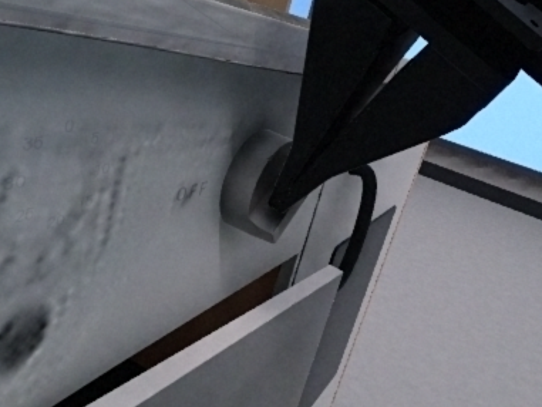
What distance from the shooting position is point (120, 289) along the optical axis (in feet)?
0.498

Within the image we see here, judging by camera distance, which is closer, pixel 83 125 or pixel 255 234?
pixel 83 125

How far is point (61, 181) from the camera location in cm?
11.6

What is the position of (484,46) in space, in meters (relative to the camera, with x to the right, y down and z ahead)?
(0.052, -0.038, 0.121)

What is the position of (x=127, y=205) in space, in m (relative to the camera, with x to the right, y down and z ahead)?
(-0.039, 0.001, 0.139)

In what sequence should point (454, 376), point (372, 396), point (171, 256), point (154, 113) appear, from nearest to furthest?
point (154, 113), point (171, 256), point (372, 396), point (454, 376)

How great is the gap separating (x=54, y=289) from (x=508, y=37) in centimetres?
12.4

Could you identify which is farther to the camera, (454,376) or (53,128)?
(454,376)

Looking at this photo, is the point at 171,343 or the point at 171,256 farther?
the point at 171,343

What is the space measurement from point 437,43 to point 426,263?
1862mm

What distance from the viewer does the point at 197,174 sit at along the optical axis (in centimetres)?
16.3

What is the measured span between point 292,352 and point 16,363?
0.486 feet

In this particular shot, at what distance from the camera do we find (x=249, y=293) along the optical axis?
306 mm

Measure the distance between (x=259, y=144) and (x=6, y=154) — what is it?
3.63 inches

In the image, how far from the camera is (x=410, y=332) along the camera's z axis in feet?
4.529

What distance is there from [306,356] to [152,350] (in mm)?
128

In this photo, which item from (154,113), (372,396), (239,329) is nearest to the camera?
(154,113)

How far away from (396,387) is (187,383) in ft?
3.519

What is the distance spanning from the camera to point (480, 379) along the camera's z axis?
1252 millimetres

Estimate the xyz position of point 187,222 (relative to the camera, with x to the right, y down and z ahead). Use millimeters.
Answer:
(-28, 6, 169)

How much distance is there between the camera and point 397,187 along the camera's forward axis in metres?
0.459

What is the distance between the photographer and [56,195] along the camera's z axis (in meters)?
0.117

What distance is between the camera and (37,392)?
0.138m
